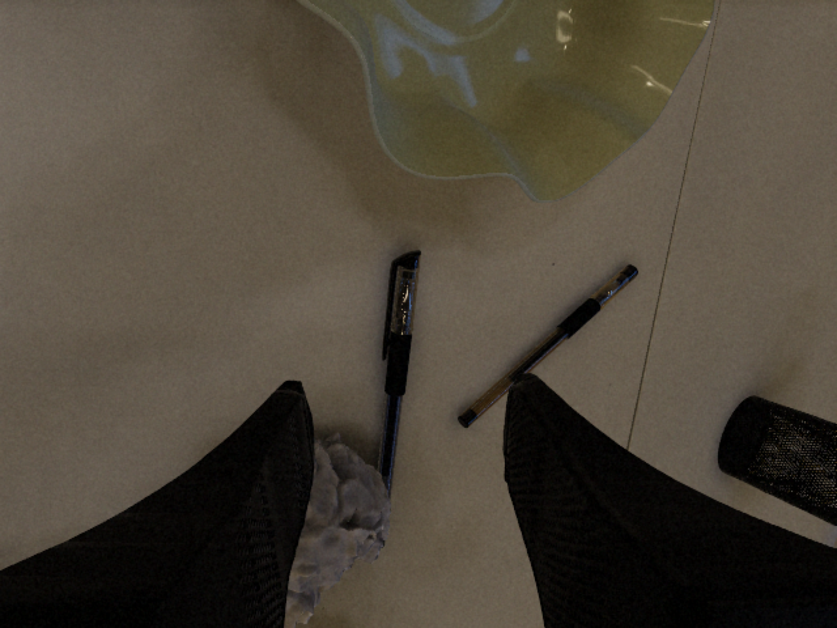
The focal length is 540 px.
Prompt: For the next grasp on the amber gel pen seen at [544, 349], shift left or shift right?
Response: right

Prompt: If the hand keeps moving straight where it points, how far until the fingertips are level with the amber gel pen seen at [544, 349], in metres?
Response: 0.169 m

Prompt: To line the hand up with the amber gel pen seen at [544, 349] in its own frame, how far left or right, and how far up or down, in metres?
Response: right by 0.080 m, down by 0.075 m

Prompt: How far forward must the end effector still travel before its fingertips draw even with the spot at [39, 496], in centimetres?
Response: 4.8 cm

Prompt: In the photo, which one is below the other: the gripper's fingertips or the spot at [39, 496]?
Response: the spot at [39, 496]

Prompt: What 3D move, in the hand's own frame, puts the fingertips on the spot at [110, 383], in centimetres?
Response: left by 10.4 cm, down by 3.1 cm, forward by 6.7 cm

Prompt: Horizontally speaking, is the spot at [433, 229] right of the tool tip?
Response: yep

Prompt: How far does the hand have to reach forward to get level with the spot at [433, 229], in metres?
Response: 0.146 m

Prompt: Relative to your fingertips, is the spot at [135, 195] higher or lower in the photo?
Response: higher

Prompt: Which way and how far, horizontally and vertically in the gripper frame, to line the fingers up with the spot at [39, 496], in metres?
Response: left by 0.127 m, down by 0.065 m

